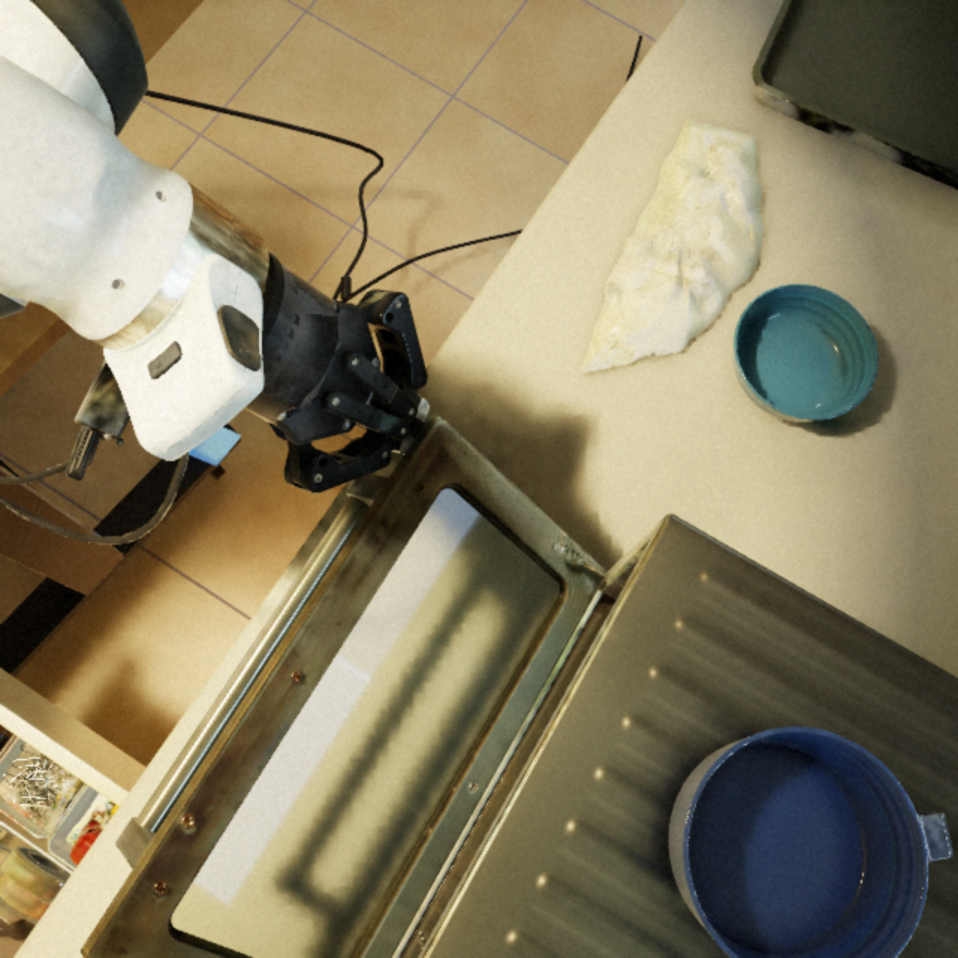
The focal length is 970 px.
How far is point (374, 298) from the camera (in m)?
0.559
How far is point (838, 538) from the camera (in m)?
0.782
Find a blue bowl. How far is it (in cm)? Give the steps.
Location: (843, 859)
Edge pixels: (669, 841), (950, 841)
Span in pixels = 950 − 669 = 281 px
Real span ≈ 12.6 cm
Depth = focal length × real span ÷ span in pixels = 970 × 12.6 ÷ 281 = 43.5 cm
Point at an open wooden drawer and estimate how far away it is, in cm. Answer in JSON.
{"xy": [48, 719], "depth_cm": 83.6}
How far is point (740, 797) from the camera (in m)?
0.470
